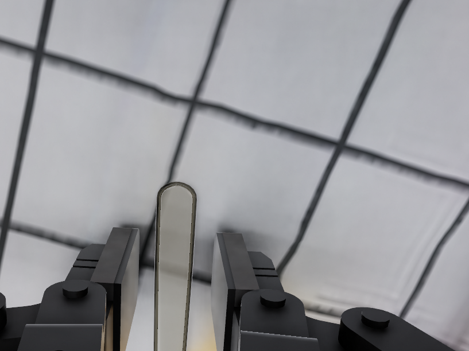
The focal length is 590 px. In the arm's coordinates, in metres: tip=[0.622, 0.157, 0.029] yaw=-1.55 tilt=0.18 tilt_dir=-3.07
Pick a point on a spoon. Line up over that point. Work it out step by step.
Spoon: pixel (169, 339)
Spot straight below the gripper: (175, 259)
Error right in the picture ≈ -0.001 m
Error up in the picture ≈ -0.027 m
Picture right, in the arm's axes = (cos(yaw), sin(yaw)) = (cos(-1.55), sin(-1.55)) = (0.021, -1.000)
Picture up, in the arm's axes = (-sin(yaw), cos(yaw)) = (1.000, 0.021)
Move = error right × picture right + error up × picture up = -0.001 × (0.021, -1.000) + (-0.027) × (1.000, 0.021) = (-0.027, 0.000) m
Goal = tip + move = (0.622, 0.157) + (-0.027, 0.000) = (0.595, 0.157) m
Length of the move = √((-0.027)² + 0.000²) = 0.027 m
Lined up before the move (within 0.02 m)? 0.027 ≥ 0.02, so no
